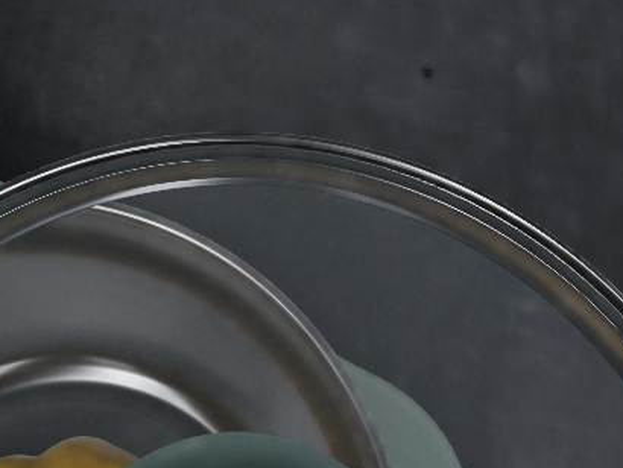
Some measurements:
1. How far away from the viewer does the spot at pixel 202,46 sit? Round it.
The spot at pixel 202,46 sits about 39 cm away.
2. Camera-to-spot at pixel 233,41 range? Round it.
Its depth is about 40 cm.
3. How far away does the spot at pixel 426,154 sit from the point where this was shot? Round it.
Its depth is about 39 cm.
